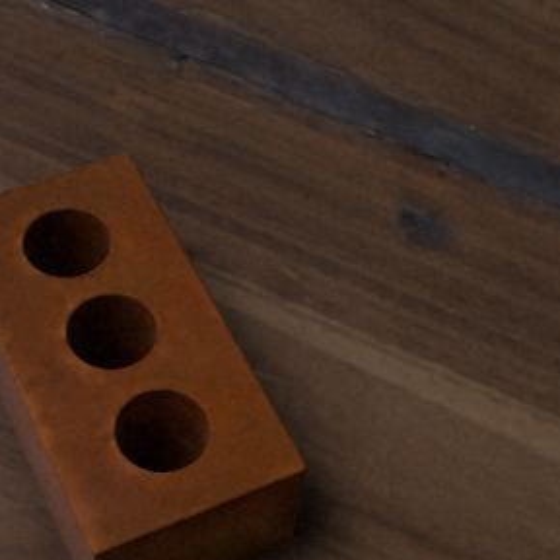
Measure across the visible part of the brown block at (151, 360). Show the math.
True size ≈ 5.7 cm
Edges: (11, 423), (229, 327)
Apparent size = √((229 − 11)² + (423 − 327)²) = 238 px
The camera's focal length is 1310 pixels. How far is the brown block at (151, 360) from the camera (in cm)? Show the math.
Depth = focal length × true size / apparent size = 1310 × 5.7 / 238 = 31.4 cm
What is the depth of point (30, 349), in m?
0.294
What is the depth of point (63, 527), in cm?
30.0
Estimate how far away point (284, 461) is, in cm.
28.1
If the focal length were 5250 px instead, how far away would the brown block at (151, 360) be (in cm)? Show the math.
Depth = focal length × true size / apparent size = 5250 × 5.7 / 238 = 125.7 cm
